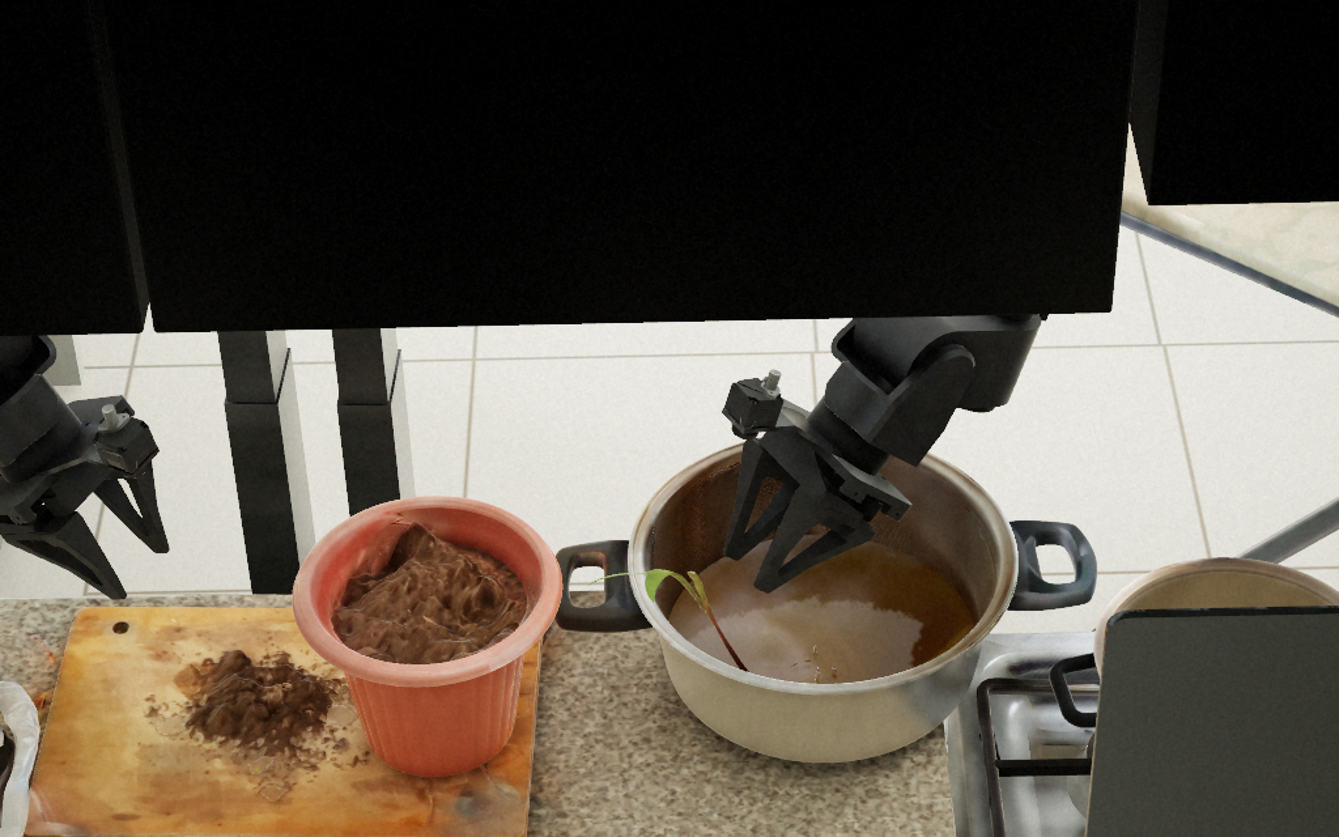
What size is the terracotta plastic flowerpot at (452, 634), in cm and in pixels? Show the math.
True span ≈ 17.4 cm
Edge pixels: (374, 506), (512, 733)
Span in the image = sqrt((512 - 374)^2 + (733 - 506)^2) = 266 px
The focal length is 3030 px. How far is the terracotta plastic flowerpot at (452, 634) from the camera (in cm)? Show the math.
Distance from the camera = focal length * true span / span in the image = 3030 * 17.4 / 266 = 198.2 cm
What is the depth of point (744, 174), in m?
1.149
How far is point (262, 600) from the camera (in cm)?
213.1
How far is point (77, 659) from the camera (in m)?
2.072
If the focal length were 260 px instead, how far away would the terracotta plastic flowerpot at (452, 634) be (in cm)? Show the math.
Distance from the camera = focal length * true span / span in the image = 260 * 17.4 / 266 = 17.0 cm
